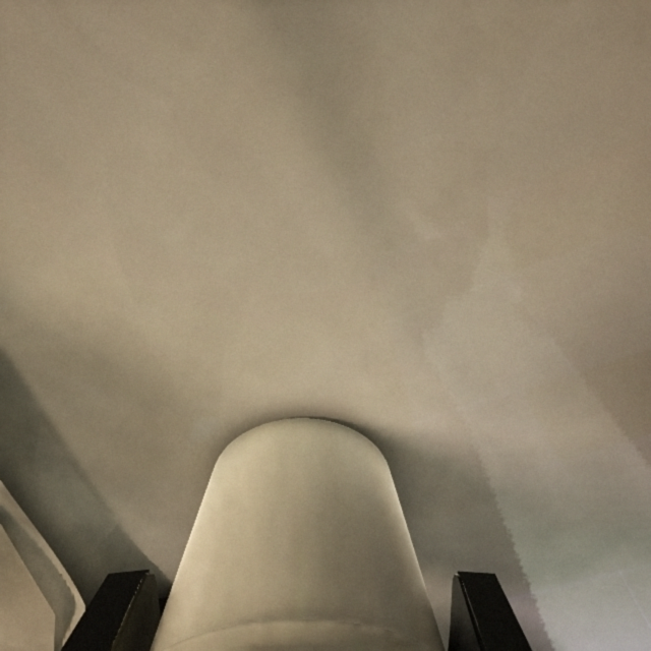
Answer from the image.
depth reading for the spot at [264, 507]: 7.3cm
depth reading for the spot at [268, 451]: 8.4cm
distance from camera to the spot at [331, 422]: 9.2cm
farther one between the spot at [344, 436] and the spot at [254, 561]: The spot at [344, 436]
